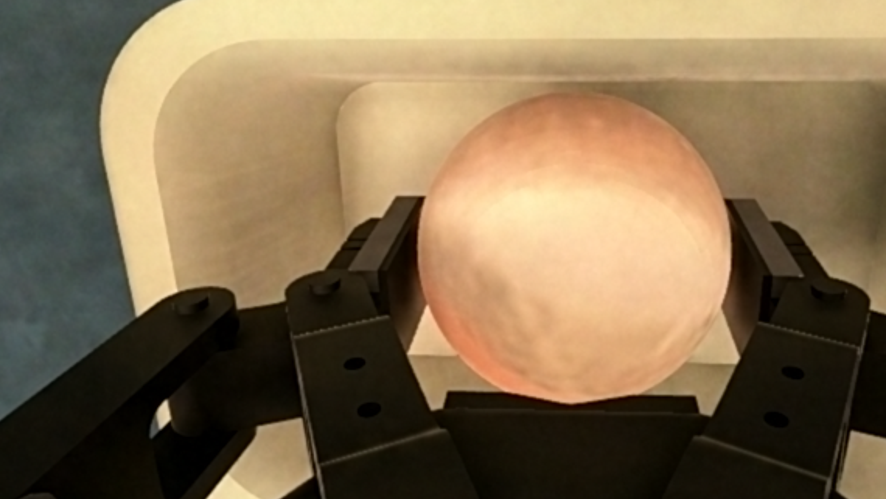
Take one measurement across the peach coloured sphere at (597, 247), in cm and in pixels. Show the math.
True size ≈ 5.8 cm
Endpoints: (418, 247), (730, 247)
Size in pixels = 730 - 418 = 312 px
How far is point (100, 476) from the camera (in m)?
0.081
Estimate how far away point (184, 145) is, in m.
0.138
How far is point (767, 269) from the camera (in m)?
0.117
